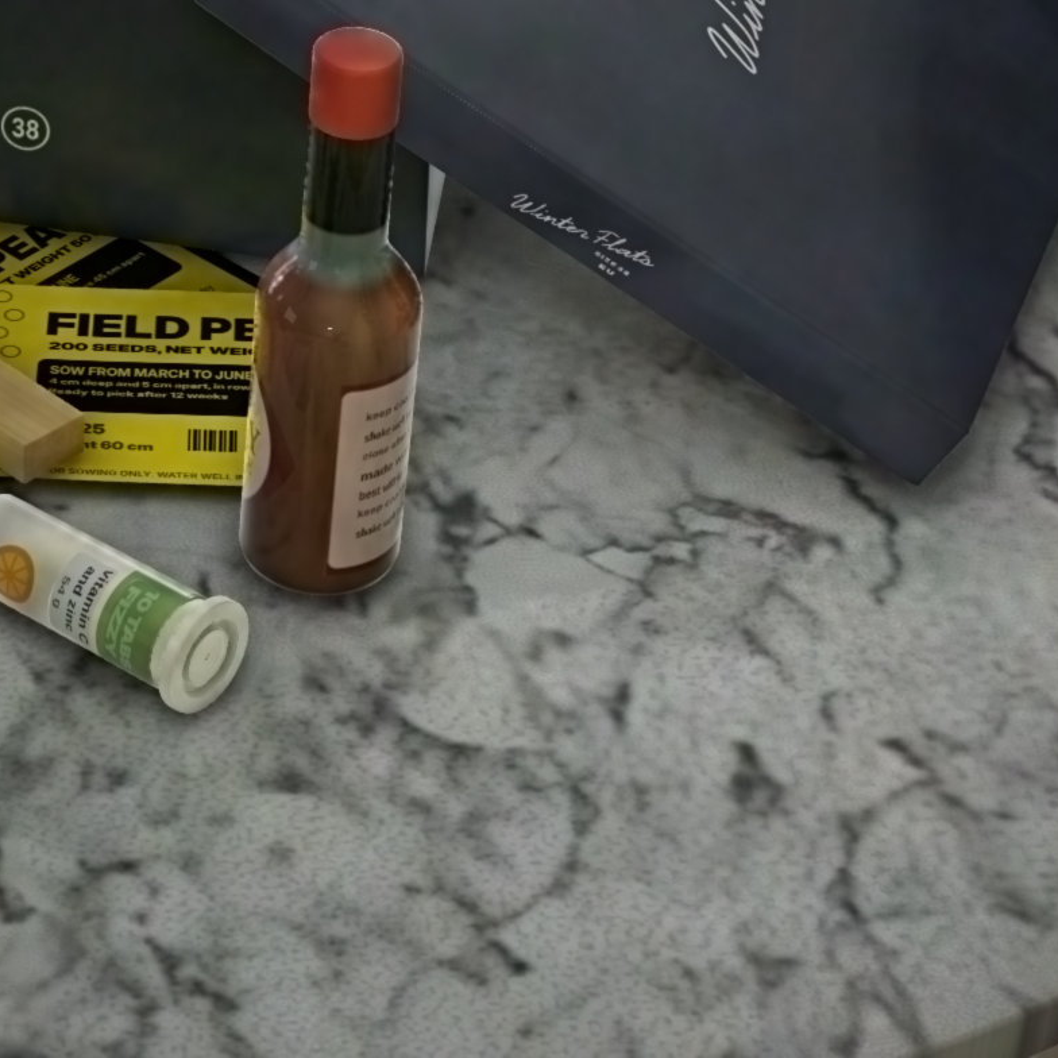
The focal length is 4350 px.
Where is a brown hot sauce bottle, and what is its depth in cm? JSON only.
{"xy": [331, 441], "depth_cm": 125.9}
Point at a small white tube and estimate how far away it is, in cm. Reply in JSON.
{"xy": [41, 574], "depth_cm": 125.6}
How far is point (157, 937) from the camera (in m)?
1.174
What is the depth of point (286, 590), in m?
1.299
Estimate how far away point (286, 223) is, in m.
1.427
